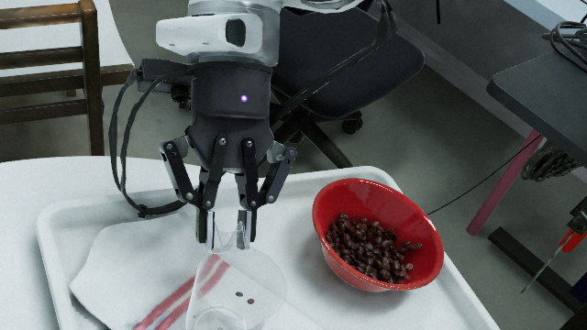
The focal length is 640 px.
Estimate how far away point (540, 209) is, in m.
2.242
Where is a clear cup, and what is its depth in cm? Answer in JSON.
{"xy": [230, 269], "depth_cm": 59.9}
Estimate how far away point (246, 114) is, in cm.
57.6
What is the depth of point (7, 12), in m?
1.132
